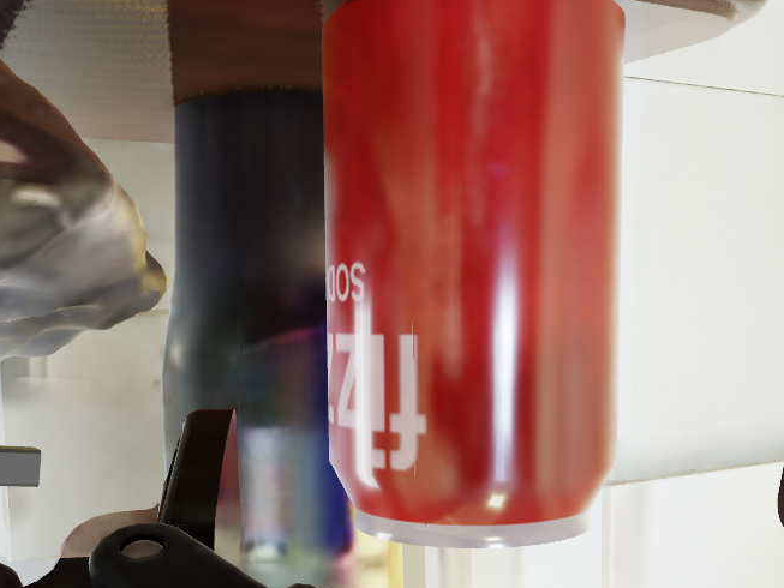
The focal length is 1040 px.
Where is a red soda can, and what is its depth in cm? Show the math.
Position in the image: (518, 82)
Opposite edges: (325, 259), (620, 259)
Size in the image = 620 - 325 = 295 px
Physical size ≈ 6.3 cm
Depth = focal length × physical size / size in the image = 1040 × 6.3 / 295 = 22.2 cm
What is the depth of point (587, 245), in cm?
21.4
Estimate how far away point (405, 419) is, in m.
0.216
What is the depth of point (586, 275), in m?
0.215
